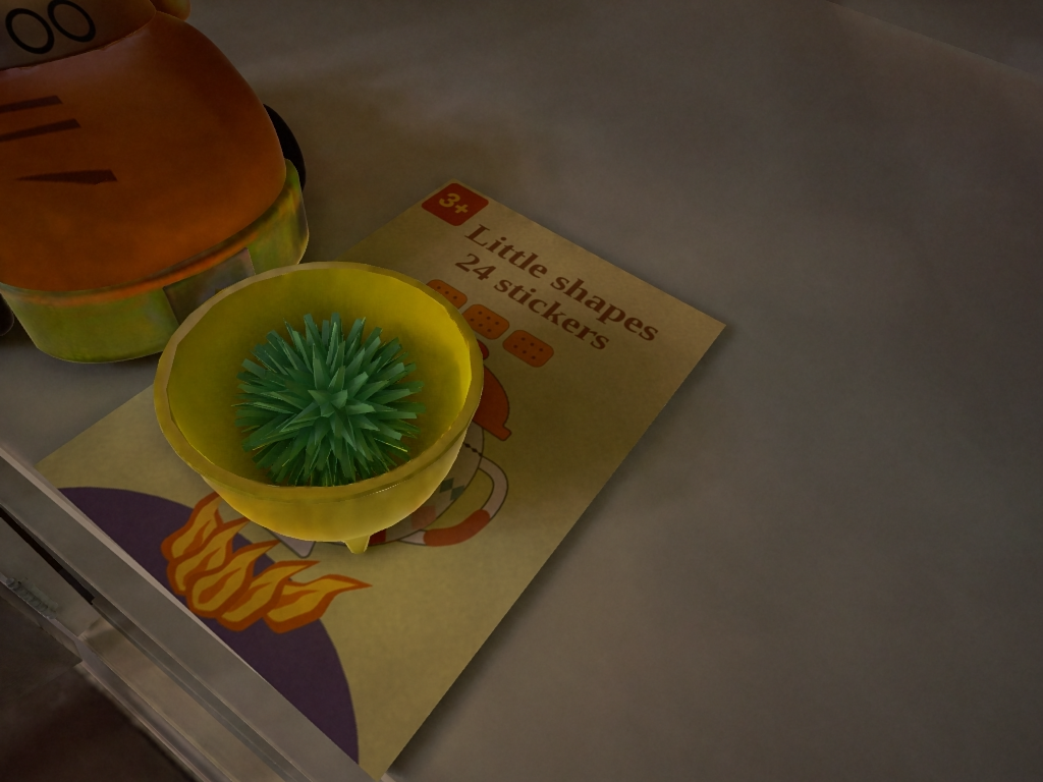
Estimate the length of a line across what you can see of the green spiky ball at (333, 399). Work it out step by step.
Actual span ~ 3.6 cm
Edges: (246, 399), (410, 399)
Apparent span = 410 - 246 = 164 px
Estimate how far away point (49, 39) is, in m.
0.147
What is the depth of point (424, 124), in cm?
25.1
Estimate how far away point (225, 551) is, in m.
0.143
